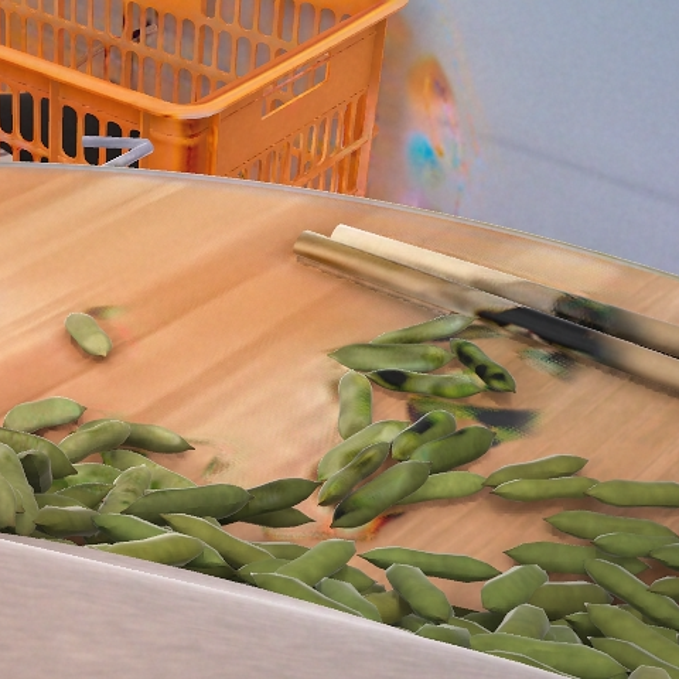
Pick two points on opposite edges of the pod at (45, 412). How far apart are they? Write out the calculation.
Real size: about 3.2 cm
Endpoints: (2, 423), (81, 404)
Size in the image = sqrt((81 - 2)^2 + (423 - 404)^2) = 81 px
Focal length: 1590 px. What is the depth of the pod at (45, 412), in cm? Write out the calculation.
Distance = focal length * real size / size in the image = 1590 * 3.2 / 81 = 62.8 cm
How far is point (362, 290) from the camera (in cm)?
69.7
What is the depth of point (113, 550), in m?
0.436
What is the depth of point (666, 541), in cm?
54.7
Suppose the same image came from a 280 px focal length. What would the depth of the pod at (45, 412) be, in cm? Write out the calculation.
Distance = focal length * real size / size in the image = 280 * 3.2 / 81 = 11.1 cm
